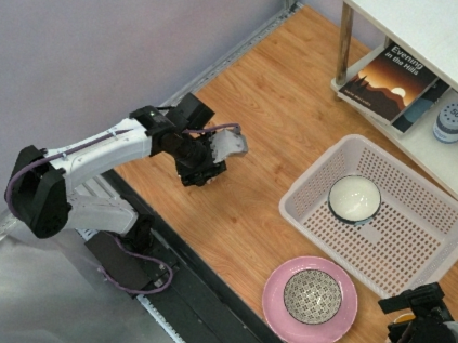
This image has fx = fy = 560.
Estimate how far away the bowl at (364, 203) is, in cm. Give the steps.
Physical size ~ 12.1 cm
Edge pixels: (327, 200), (381, 200)
Size in the image = 381 - 327 = 54 px
Distance = focal length * physical size / size in the image = 560 * 12.1 / 54 = 125.5 cm
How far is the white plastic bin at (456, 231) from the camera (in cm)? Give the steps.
Physical size ~ 35.3 cm
Edge pixels: (313, 164), (447, 271)
Size in the image = sqrt((447 - 313)**2 + (271 - 164)**2) = 171 px
Distance = focal length * physical size / size in the image = 560 * 35.3 / 171 = 115.6 cm
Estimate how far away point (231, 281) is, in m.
1.229
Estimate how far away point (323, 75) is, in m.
1.445
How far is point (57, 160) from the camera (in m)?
0.887
